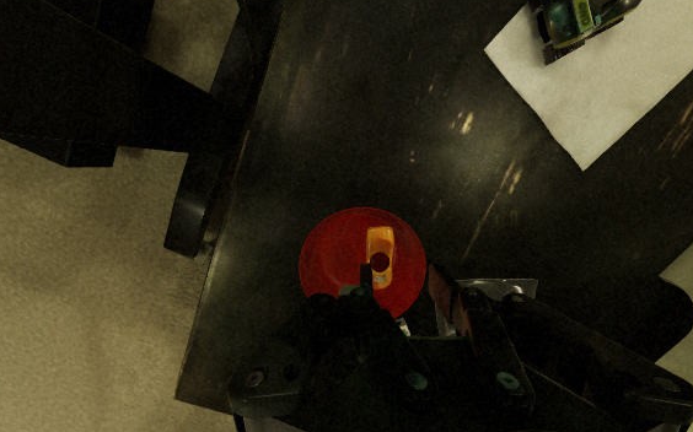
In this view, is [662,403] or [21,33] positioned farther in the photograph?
[21,33]

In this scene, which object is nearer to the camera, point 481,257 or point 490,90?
point 490,90

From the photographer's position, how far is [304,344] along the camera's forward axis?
0.093m

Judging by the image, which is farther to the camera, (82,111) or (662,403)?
(82,111)

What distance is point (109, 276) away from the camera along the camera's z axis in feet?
2.233

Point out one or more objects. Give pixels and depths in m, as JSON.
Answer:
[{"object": "small yellow car", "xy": [375, 237], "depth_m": 0.250}, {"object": "cord", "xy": [253, 57], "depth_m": 0.350}]

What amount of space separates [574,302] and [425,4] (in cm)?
36.8

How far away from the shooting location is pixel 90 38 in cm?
21.7

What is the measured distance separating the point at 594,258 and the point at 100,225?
1.027 meters

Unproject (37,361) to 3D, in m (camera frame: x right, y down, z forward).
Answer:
(-0.943, 0.449, 0.726)

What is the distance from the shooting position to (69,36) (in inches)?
8.00

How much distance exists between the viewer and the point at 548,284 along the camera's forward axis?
27.9cm

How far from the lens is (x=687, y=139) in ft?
0.828

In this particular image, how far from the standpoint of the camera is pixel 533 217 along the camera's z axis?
0.265 meters

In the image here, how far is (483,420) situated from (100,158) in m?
0.780

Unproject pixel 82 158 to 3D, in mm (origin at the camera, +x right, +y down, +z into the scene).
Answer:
(-545, -115, 514)

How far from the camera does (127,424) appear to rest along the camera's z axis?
764 millimetres

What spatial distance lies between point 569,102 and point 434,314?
26.4 cm
